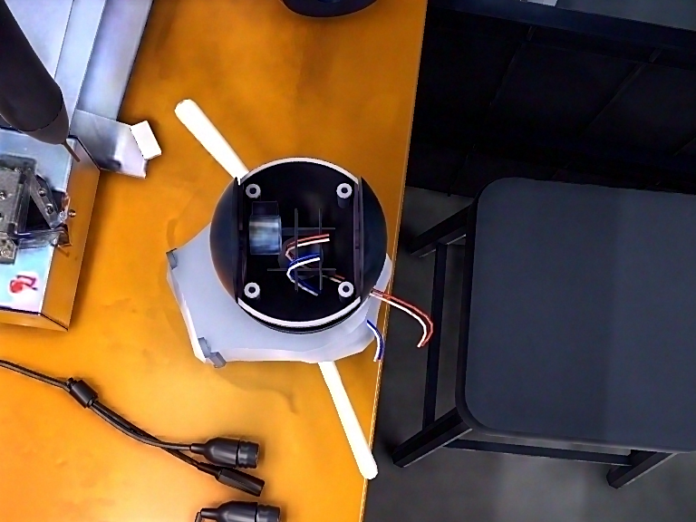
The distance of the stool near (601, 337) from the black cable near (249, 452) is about 48.3 cm.
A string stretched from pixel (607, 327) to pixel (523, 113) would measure 28.9 cm.
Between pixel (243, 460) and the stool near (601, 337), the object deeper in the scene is the stool near (601, 337).
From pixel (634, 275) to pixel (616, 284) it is 2.2 cm.
